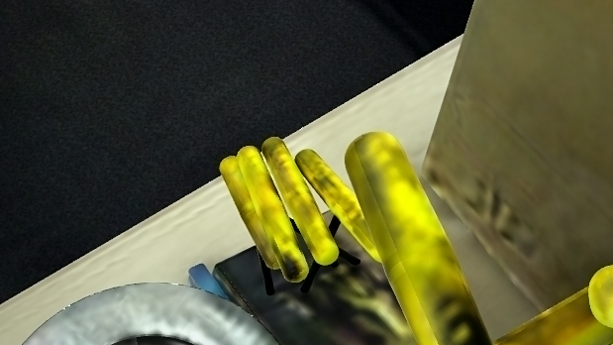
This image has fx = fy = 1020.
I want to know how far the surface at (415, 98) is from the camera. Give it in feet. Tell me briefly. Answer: Maybe 2 feet.
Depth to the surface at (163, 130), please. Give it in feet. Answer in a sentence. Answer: It's roughly 5 feet from the lens.
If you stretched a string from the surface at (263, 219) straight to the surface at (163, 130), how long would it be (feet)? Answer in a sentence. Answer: They're about 4 feet apart.
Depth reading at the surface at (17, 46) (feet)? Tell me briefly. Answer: Close to 5 feet.
